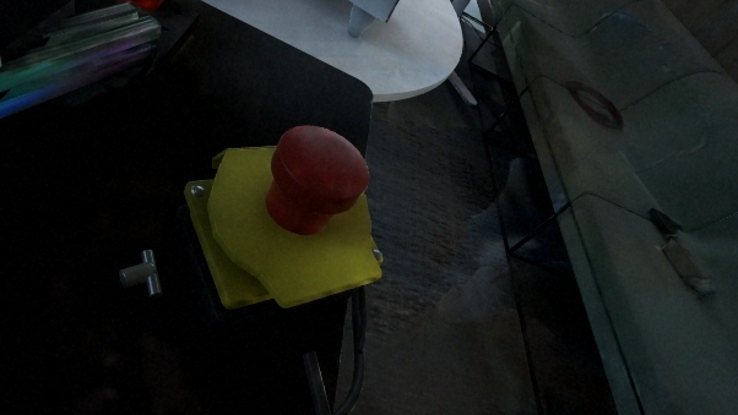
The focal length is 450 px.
(1) What's the distance to the stop button at [269, 233] from the camera position? Measure in metres.
Solution: 0.182
(2) Point [197, 134] and the stop button at [269, 233]: distance? Measure in metres.
Solution: 0.123
(3) camera to point [74, 289] distance pls
Measure in metres.
Solution: 0.187
(4) which one is more distant point [728, 334] or point [698, 391]
Solution: point [728, 334]
(5) How much further from the lens than point [126, 255] is point [197, 134]? Measure in metres.
Solution: 0.066
(6) What's farther from the viewpoint: point [26, 369] or point [215, 171]?
Solution: point [215, 171]
